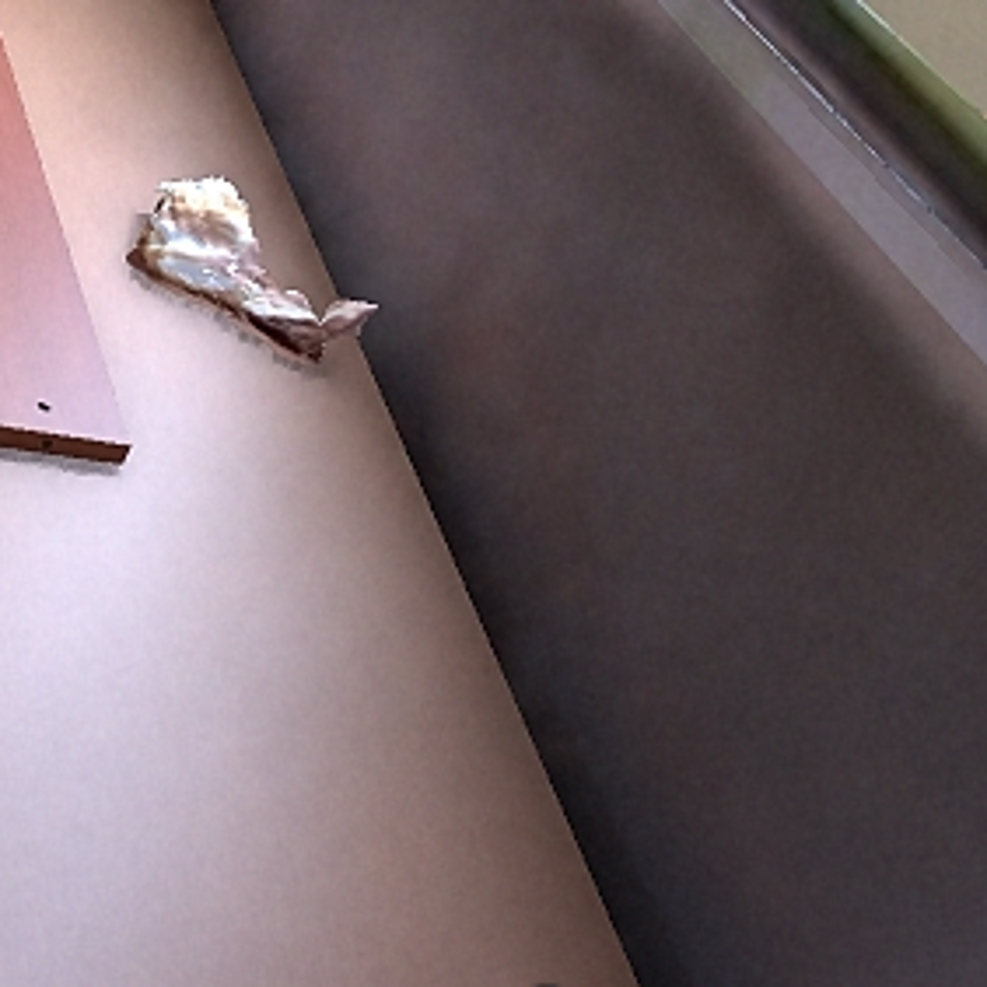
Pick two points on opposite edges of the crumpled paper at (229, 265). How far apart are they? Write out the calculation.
Physical size ≈ 16.2 cm
Opposite edges: (157, 207), (326, 342)
Size in the image = √((326 - 157)² + (342 - 207)²) = 216 px
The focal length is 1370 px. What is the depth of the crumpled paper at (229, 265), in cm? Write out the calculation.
Distance from the camera = focal length × physical size / size in the image = 1370 × 16.2 / 216 = 102.8 cm
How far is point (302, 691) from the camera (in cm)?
80.1
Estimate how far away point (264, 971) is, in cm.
65.3
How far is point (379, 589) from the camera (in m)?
0.90
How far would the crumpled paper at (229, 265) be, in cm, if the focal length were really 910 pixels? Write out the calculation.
Distance from the camera = focal length × physical size / size in the image = 910 × 16.2 / 216 = 68.2 cm
